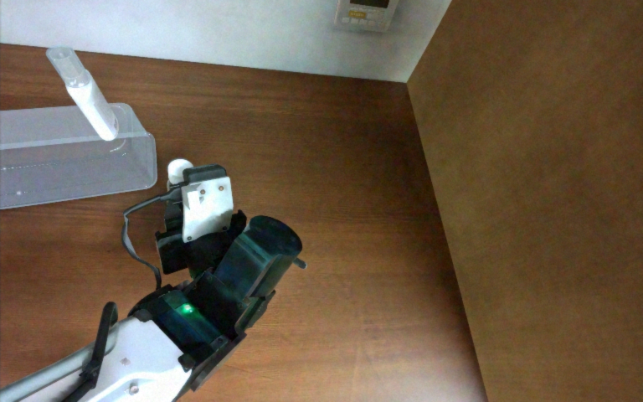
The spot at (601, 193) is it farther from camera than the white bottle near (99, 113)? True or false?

False

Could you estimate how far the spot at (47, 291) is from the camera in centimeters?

~47.6 centimeters

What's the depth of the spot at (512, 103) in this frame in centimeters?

~48.1 centimeters

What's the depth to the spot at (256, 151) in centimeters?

~65.8 centimeters

